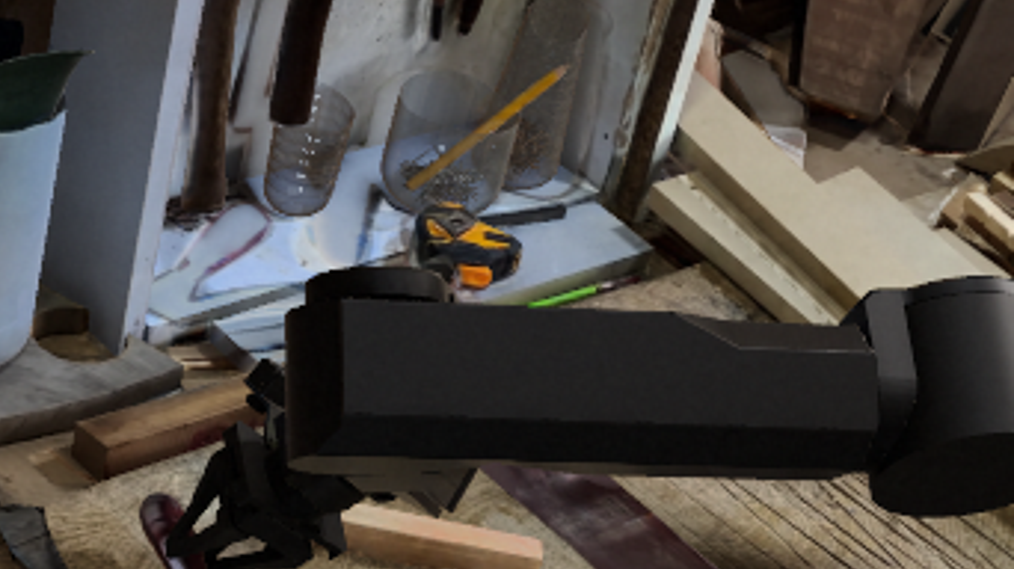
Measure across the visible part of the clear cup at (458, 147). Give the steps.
Actual size ≈ 10.3 cm
Edge pixels: (388, 128), (509, 161)
Size in pixels = √((509 − 388)² + (161 − 128)²) = 125 px
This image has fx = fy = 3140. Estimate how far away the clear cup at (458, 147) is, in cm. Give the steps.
Distance from the camera = focal length × actual size ÷ size in pixels = 3140 × 10.3 ÷ 125 = 258.7 cm
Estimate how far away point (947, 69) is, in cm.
287.8
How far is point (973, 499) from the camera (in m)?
1.879
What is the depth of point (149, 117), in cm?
229.8
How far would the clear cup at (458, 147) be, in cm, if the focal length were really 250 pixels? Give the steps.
Distance from the camera = focal length × actual size ÷ size in pixels = 250 × 10.3 ÷ 125 = 20.6 cm
